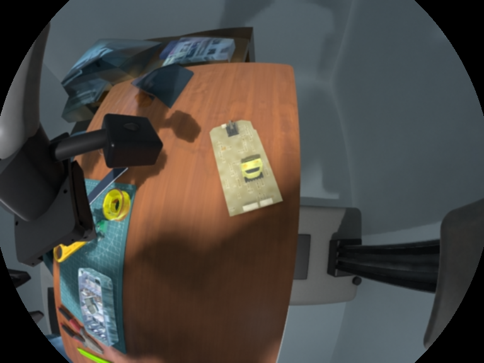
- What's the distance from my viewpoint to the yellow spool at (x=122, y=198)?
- Around 20.6 cm.
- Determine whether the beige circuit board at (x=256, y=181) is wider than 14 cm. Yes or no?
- No.
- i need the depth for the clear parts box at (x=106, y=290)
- Around 16.3 cm.
